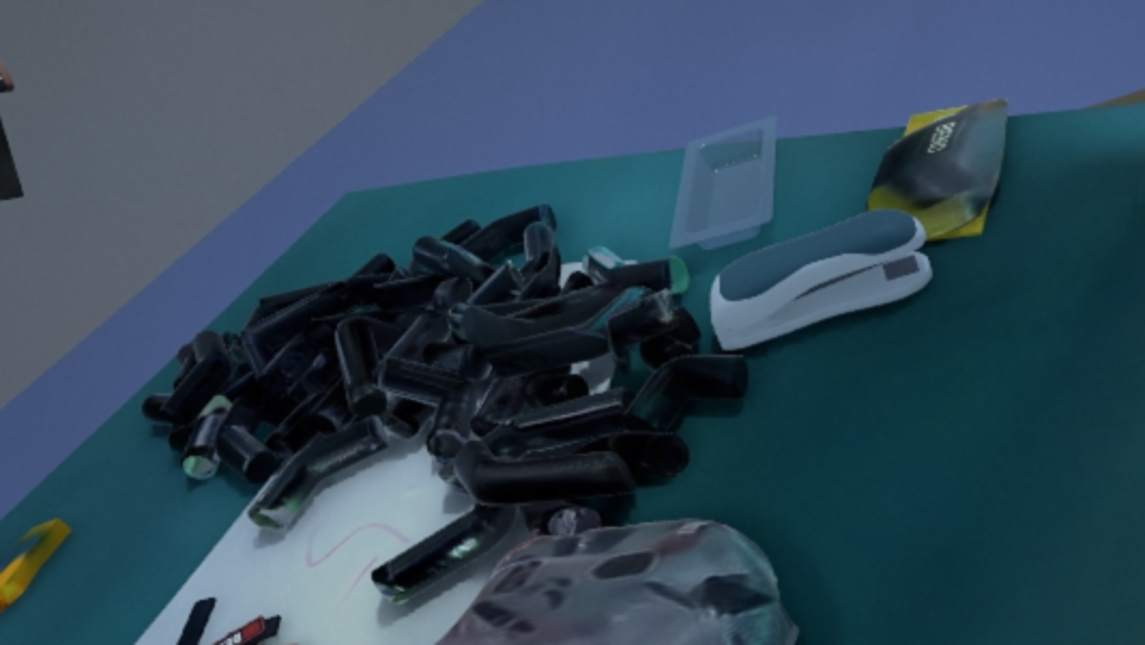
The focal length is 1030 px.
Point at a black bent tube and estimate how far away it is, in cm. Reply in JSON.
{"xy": [278, 495], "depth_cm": 59.6}
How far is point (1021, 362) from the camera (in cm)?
48.6
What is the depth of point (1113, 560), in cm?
39.1
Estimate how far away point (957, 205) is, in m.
0.580
